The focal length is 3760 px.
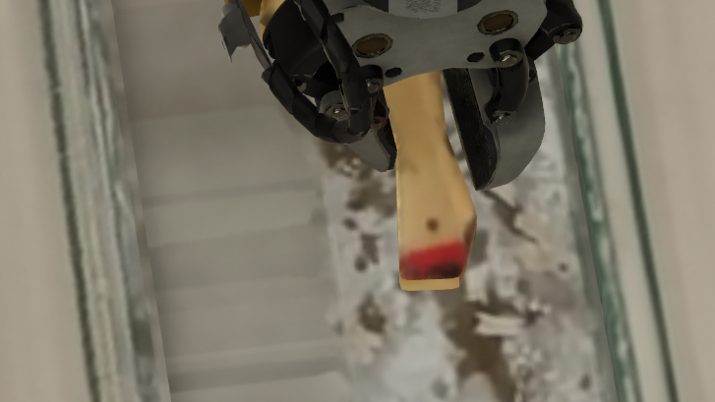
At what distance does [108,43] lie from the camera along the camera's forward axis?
4.328ft

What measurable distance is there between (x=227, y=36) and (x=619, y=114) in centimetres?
24.8

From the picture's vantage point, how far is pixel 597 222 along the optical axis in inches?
50.38

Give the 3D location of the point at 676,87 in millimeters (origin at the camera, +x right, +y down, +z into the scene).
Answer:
(109, -39, 1290)

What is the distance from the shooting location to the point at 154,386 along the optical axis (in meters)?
1.25

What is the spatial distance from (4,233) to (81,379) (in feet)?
0.20

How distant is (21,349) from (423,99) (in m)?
0.16

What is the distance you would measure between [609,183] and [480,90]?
0.12 metres

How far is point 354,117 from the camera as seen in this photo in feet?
3.46

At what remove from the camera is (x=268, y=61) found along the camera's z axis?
1.10 metres

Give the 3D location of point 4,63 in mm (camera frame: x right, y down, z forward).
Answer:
(-123, -48, 1307)

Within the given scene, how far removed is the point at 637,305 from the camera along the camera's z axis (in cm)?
126.4

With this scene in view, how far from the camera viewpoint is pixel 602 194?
50.60 inches

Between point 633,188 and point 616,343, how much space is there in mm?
60

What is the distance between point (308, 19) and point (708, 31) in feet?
0.96

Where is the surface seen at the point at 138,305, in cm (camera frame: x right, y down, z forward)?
(-7.4, 3.5, 126.6)

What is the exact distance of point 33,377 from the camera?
49.02 inches

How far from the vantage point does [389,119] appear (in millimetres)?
1228
